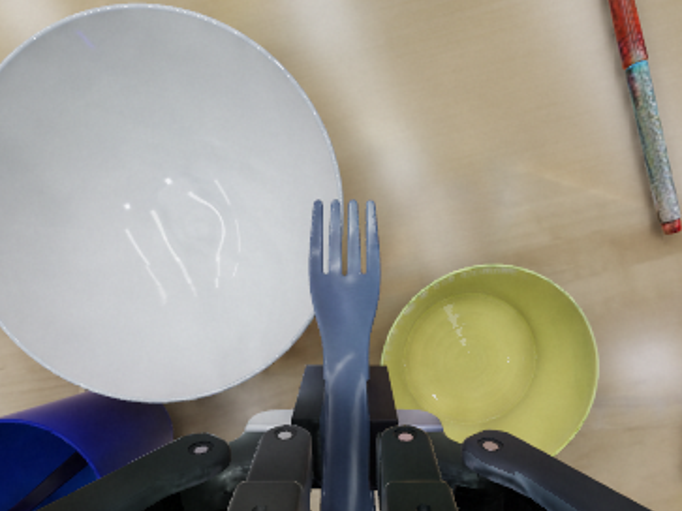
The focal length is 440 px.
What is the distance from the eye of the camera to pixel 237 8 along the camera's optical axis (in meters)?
0.289

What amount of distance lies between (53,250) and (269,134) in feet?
0.423

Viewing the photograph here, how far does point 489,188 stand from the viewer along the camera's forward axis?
28.0cm

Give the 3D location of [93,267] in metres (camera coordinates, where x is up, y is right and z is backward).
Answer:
(-0.013, -0.137, -0.251)

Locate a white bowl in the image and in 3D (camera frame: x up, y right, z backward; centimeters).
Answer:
[147,278], at (-2.0, -11.3, -26.3)

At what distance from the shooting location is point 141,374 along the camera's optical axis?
0.714 feet

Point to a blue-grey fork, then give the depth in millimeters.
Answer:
[348,493], 112 millimeters

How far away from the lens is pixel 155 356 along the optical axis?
0.753 ft

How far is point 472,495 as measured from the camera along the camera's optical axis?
8.8 cm

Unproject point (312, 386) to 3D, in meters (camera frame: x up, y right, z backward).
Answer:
(-0.040, -0.008, -0.124)

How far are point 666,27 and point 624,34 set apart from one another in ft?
0.112

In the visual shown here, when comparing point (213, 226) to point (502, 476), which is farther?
point (213, 226)

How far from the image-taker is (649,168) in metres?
0.271

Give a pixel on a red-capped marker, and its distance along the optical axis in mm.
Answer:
[664, 185], 266 mm

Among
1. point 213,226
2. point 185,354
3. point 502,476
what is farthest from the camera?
point 213,226

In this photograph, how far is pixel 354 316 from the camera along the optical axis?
0.475ft

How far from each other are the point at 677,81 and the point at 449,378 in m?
0.225

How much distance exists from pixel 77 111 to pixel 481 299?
0.790ft

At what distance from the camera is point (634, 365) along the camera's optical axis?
0.891ft

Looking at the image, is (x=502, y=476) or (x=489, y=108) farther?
(x=489, y=108)
